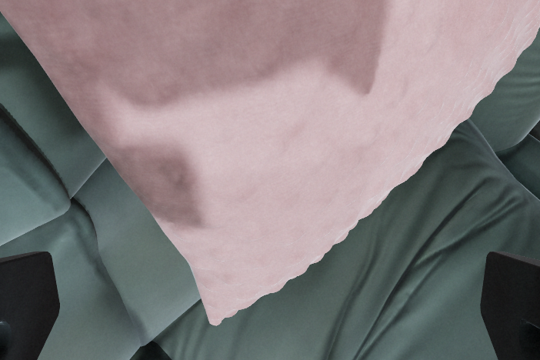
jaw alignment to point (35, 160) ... left: 8.9 cm / up: 0.3 cm
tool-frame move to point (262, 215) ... left: 0.6 cm / down: 1.2 cm / forward: 5.6 cm
